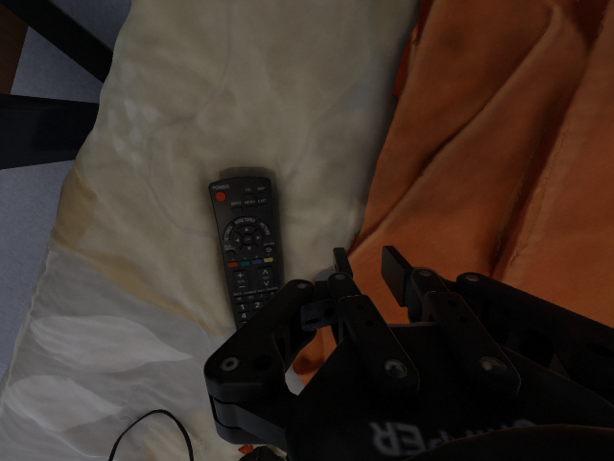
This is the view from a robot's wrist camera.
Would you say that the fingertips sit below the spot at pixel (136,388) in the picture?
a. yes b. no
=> b
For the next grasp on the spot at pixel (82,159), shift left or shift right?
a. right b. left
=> b
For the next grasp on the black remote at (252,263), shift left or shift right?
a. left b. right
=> a
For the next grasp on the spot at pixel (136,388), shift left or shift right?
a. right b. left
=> b
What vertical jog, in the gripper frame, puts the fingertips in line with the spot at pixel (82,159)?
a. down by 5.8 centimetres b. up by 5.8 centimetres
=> b
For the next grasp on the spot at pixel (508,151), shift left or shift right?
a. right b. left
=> a
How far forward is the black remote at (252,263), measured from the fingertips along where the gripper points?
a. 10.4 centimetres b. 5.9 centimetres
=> b
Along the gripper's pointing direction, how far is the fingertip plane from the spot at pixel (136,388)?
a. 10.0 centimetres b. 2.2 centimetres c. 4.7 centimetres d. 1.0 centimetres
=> a
